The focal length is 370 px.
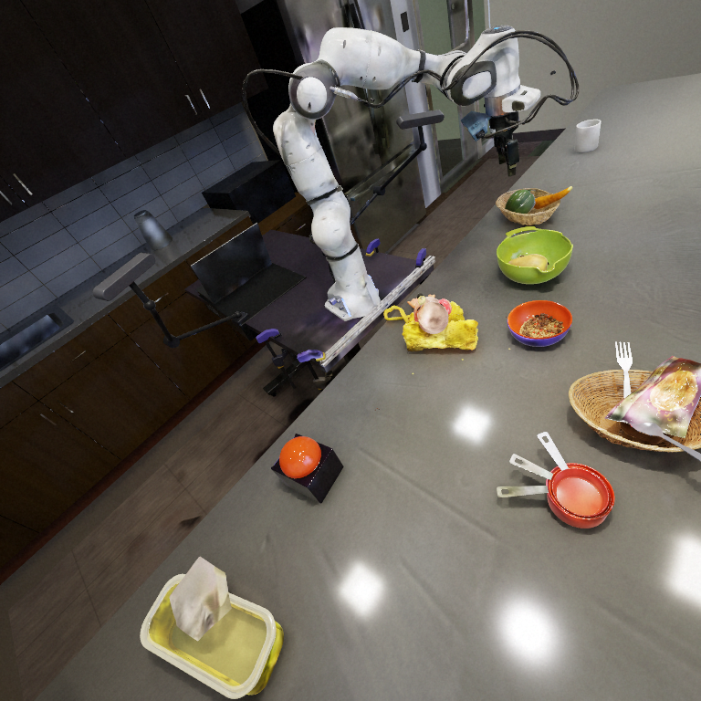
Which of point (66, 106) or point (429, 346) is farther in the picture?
point (66, 106)

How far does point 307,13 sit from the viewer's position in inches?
81.40

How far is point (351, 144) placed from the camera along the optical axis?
8.390 feet

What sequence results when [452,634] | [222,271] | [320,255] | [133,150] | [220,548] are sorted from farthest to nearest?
[133,150] → [320,255] → [222,271] → [220,548] → [452,634]

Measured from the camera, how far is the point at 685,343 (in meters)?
0.765

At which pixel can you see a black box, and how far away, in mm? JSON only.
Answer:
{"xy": [299, 465], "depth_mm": 720}

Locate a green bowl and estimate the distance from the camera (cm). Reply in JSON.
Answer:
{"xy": [557, 250], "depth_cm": 104.1}

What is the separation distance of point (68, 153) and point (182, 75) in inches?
29.25

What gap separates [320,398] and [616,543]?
65.8cm

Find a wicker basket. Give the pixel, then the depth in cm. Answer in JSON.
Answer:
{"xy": [608, 430], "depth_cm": 68.5}

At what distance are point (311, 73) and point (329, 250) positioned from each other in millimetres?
416

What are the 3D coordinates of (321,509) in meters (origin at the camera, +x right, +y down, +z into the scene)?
(-0.059, 0.325, 0.751)

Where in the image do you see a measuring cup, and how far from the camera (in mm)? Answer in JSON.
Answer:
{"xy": [584, 497], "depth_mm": 605}

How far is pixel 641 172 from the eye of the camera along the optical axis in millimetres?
1270

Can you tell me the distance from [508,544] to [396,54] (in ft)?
3.457

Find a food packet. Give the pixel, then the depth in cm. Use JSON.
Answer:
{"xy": [671, 382], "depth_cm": 62.8}

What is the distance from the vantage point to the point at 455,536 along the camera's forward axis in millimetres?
641

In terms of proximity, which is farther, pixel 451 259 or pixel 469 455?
pixel 451 259

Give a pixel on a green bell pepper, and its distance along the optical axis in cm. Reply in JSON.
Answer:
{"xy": [517, 201], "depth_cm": 122.7}

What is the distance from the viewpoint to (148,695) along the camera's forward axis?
2.007 ft

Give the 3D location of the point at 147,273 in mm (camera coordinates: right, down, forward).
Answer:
(-1143, -434, 2073)

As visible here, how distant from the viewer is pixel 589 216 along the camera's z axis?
3.870 ft

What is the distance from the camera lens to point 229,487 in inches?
78.23
